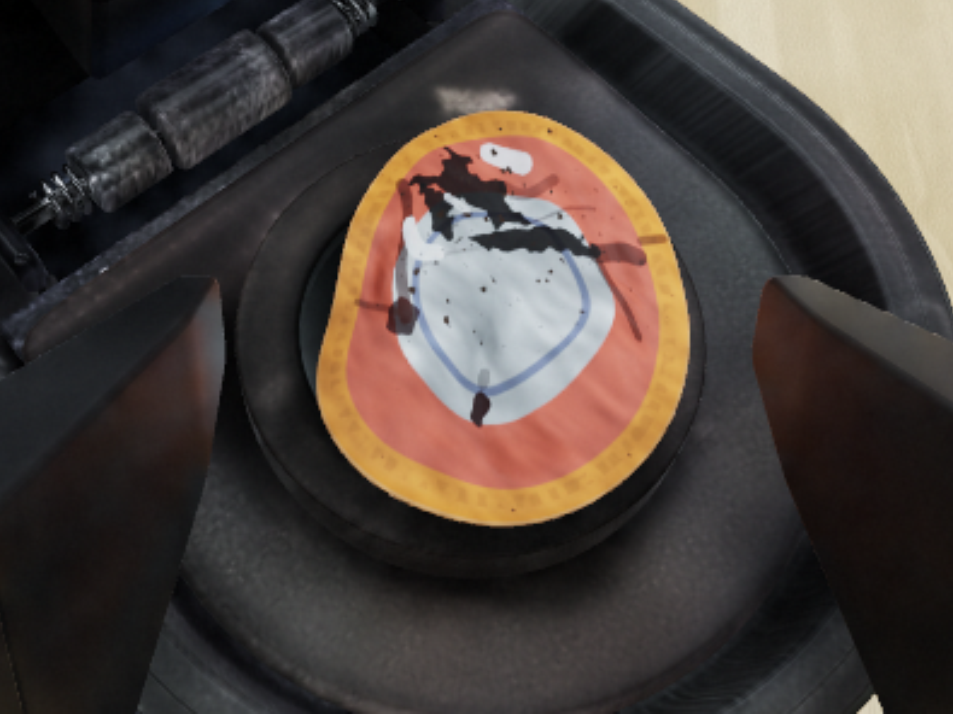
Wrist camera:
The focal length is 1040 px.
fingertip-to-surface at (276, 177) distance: 4.9 cm
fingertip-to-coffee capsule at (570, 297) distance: 1.7 cm
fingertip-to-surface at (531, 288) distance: 1.4 cm
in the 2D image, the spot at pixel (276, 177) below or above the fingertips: above
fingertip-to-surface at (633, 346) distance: 2.1 cm
